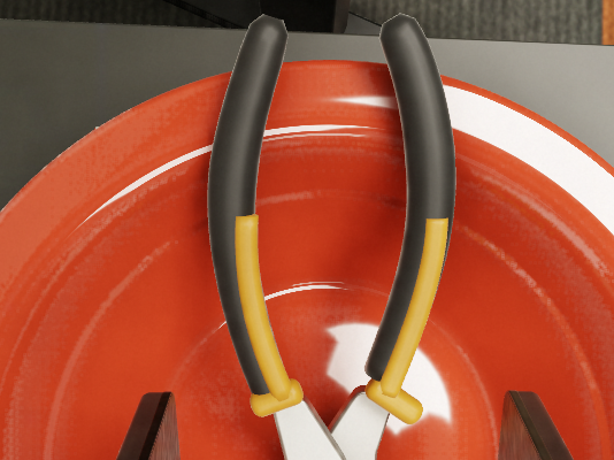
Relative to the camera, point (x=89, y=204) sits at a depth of one hundred seventy-two millimetres.
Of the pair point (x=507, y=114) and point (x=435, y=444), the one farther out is point (x=435, y=444).
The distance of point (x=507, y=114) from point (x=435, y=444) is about ninety millimetres.
